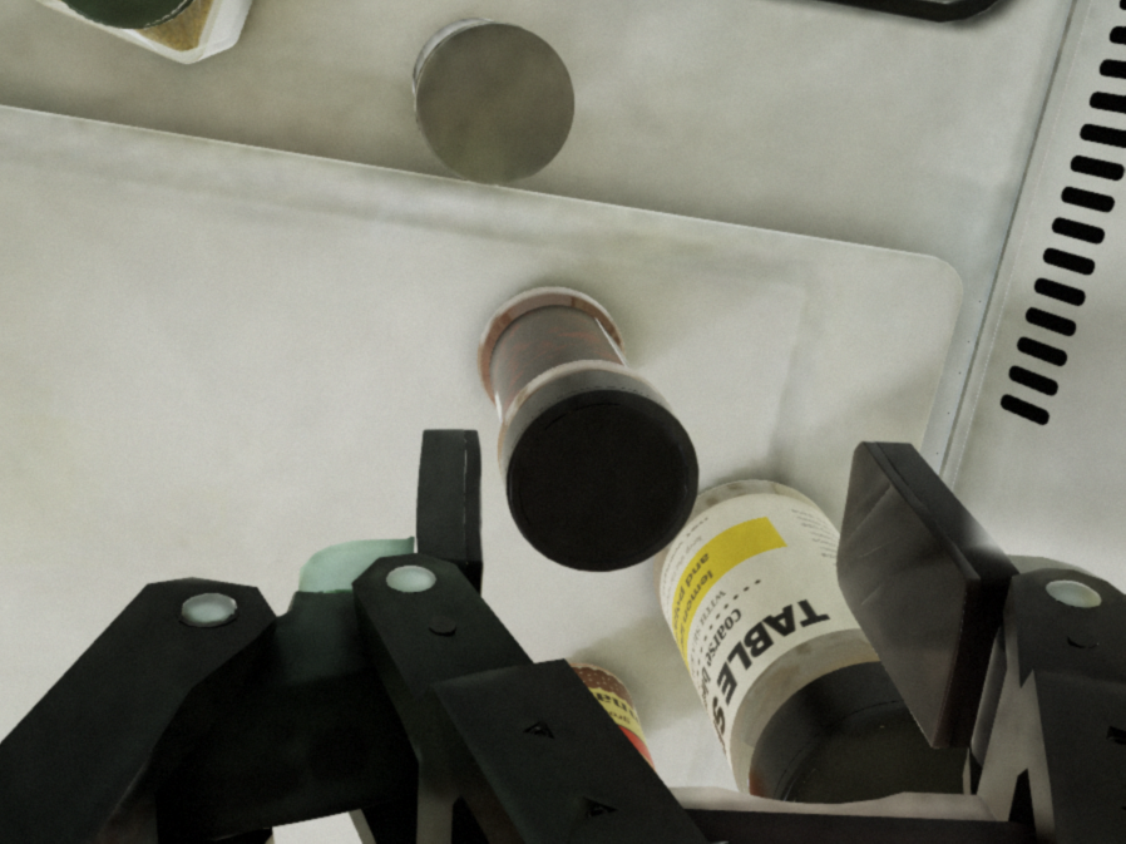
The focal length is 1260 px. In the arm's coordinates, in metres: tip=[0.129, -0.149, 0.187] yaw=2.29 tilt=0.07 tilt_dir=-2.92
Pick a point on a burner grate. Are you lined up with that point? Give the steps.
Burner grate: pixel (914, 8)
Where the gripper would land: (500, 197)
Offset right in the picture: about 0.147 m
Offset up in the picture: about 0.064 m
Picture right, in the arm's axes = (cos(yaw), sin(yaw)) = (cos(2.29), sin(2.29)) = (-0.659, 0.752)
Picture up, in the arm's axes = (-sin(yaw), cos(yaw)) = (-0.752, -0.659)
Move = offset right * picture right + offset up * picture up = 0.147 * (-0.659, 0.752) + 0.064 * (-0.752, -0.659) = (-0.145, 0.068) m
Goal = tip + move = (0.129, -0.149) + (-0.145, 0.068) = (-0.016, -0.081) m
Length of the move = sqrt((-0.145)^2 + 0.068^2) = 0.160 m
Lined up (within 0.02 m)? 0.160 >= 0.02, so no
